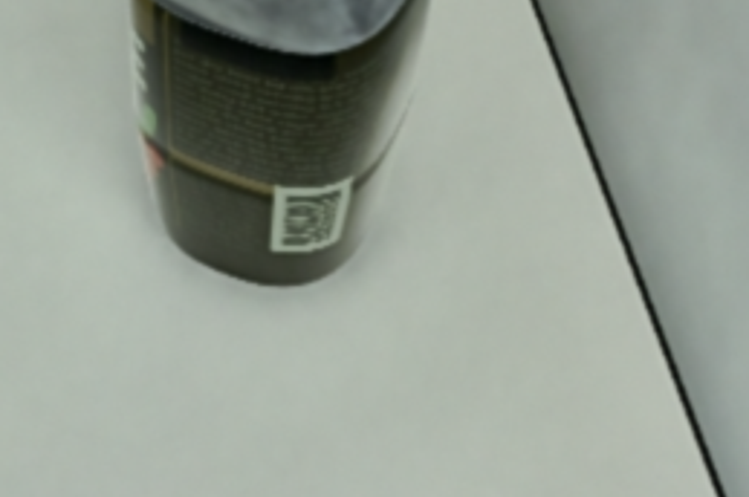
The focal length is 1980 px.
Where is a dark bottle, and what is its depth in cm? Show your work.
Pixel: (281, 186)
Endpoints: (130, 52), (421, 52)
Apparent size = 421 − 130 = 291 px
True size ≈ 6.8 cm
Depth = focal length × true size / apparent size = 1980 × 6.8 / 291 = 46.3 cm
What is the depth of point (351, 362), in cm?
52.6
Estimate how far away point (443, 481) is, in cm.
51.0
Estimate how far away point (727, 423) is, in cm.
49.9
